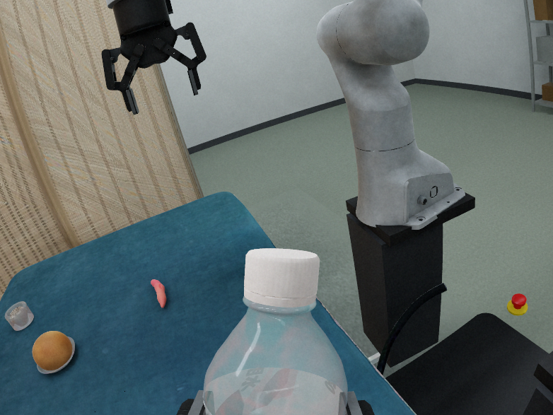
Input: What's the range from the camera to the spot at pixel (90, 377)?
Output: 46.2 cm, roughly.
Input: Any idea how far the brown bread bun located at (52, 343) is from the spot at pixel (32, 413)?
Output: Around 12.5 cm, point to point.
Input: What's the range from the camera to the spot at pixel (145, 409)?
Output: The spot at pixel (145, 409) sits about 39.8 cm away.
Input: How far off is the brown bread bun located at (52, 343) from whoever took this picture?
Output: Maybe 48.2 cm.
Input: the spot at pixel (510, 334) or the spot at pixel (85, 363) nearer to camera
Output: The spot at pixel (85, 363) is the nearer one.
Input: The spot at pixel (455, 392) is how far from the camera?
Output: 82.4 cm or so.
